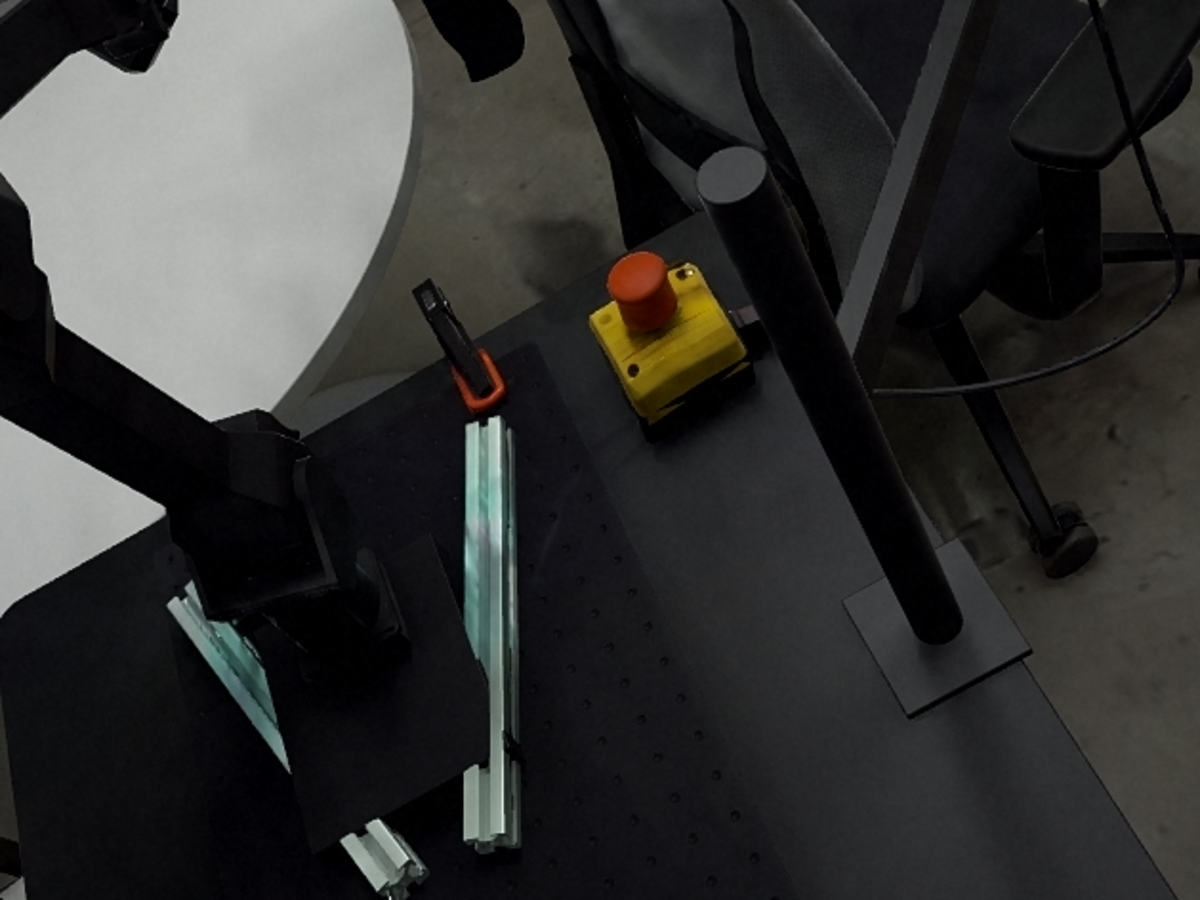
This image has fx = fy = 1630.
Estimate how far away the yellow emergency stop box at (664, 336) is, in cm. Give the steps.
Real size ≈ 8.2 cm
Endpoints: (608, 366), (724, 305)
Size in pixels = sqrt((724 - 608)^2 + (366 - 305)^2) = 131 px
Distance from the camera = focal length * real size / size in pixels = 1630 * 8.2 / 131 = 102.0 cm
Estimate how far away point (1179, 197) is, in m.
1.955
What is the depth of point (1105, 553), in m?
1.739
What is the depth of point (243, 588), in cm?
90.1
